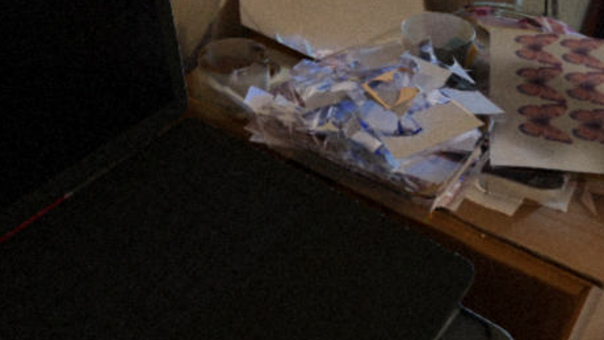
**Tell me which of the surface at [260, 240] and the butterfly sheet at [573, 110] sits nearer to the lens. Tell me briefly.**
That would be the surface at [260, 240].

**Is the surface at [500, 289] at less than 930 mm from the camera? (Y/N)**
Y

**If I'm looking through this camera, how far away is the clear plastic scrap tray at [370, 185] in mm? Tell me briefly.**
Its depth is about 525 mm.

**i need the depth for the surface at [160, 285]
In mm, please. Tell me briefly.**
Around 384 mm.

